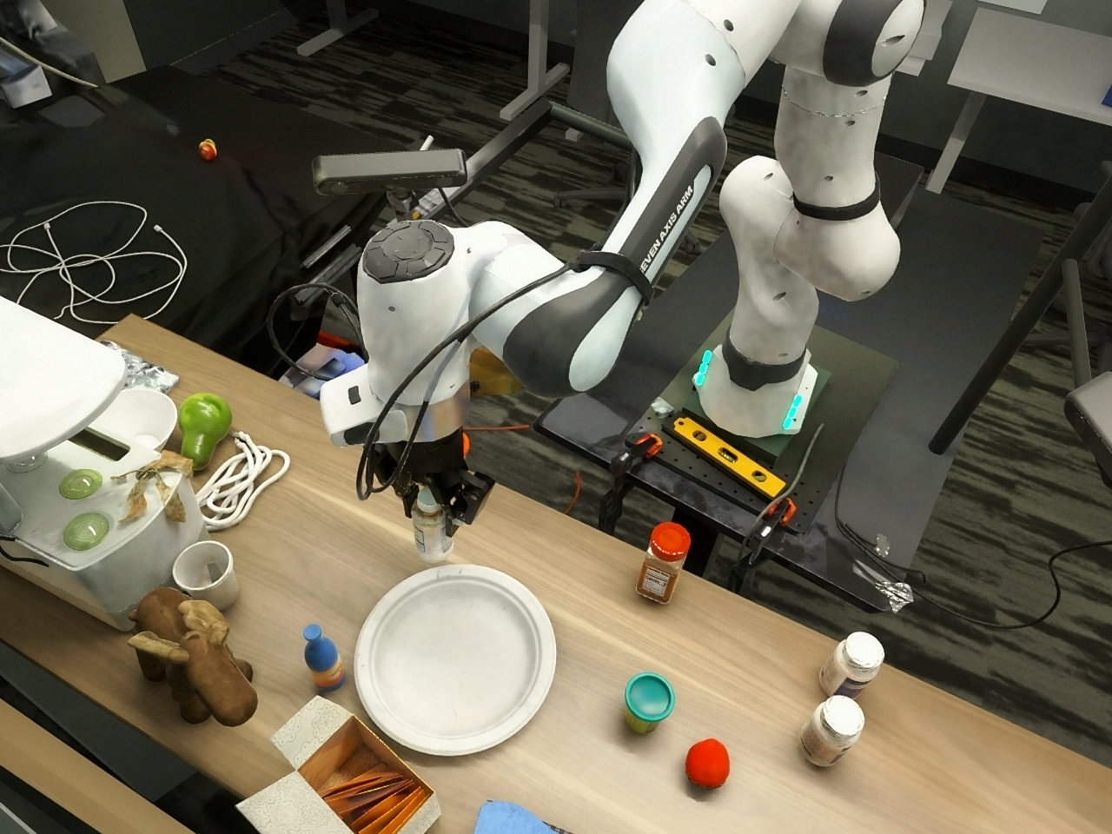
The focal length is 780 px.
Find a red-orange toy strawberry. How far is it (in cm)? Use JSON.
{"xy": [700, 765], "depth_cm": 76.7}
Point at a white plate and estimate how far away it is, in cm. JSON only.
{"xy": [423, 658], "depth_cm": 86.3}
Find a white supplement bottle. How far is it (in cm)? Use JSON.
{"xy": [815, 751], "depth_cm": 79.4}
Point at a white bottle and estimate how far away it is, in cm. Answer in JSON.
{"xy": [431, 537], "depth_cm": 82.3}
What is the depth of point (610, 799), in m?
0.78
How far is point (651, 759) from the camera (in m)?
0.81
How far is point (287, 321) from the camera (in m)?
1.62
